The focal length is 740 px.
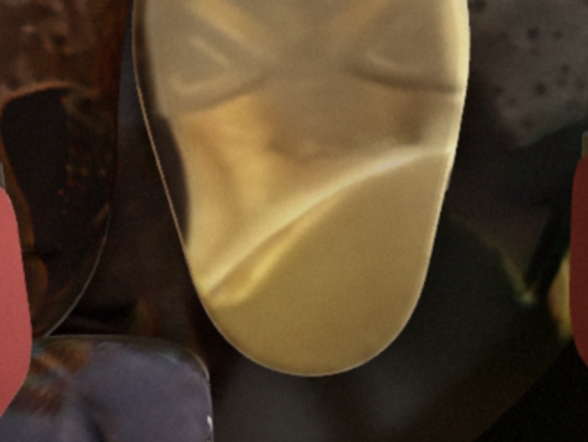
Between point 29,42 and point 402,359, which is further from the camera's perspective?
point 402,359

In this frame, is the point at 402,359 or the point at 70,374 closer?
the point at 70,374

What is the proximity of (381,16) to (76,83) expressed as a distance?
10.0 centimetres

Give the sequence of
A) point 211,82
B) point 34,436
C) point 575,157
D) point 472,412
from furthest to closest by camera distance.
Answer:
1. point 472,412
2. point 575,157
3. point 34,436
4. point 211,82

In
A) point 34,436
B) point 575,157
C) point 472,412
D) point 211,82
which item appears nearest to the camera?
point 211,82

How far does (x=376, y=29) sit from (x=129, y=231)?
0.109 metres

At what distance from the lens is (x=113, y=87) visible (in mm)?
231

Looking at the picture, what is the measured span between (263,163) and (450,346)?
10.0 cm

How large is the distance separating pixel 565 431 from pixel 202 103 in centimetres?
14.7

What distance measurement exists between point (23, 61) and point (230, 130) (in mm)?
75

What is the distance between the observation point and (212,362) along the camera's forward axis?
25.2cm

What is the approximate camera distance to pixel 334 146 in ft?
0.633

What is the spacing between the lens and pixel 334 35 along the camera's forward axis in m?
0.181

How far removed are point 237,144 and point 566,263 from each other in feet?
0.394

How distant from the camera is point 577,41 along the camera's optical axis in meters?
0.226

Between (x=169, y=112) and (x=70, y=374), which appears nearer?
(x=169, y=112)

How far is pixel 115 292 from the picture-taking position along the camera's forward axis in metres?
0.247

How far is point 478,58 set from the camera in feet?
0.748

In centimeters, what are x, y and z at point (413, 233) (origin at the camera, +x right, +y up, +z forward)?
(3.3, -0.3, 20.2)

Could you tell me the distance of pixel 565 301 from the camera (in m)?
0.245

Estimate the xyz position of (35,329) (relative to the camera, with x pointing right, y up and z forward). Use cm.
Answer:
(-8.4, -3.5, 24.1)

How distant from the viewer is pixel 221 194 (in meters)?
0.200

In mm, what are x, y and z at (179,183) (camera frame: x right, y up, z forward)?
(-31, 10, 200)
